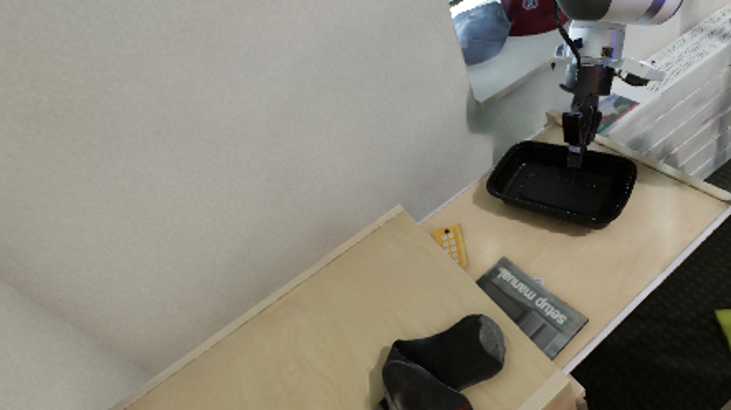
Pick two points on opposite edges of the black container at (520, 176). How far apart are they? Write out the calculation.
Physical span: about 22.5 cm
Edge pixels: (496, 165), (628, 198)
Span in the image = sqrt((628 - 496)^2 + (198 - 165)^2) = 136 px
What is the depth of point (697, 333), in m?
1.127
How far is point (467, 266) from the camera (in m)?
0.679
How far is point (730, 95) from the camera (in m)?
1.135
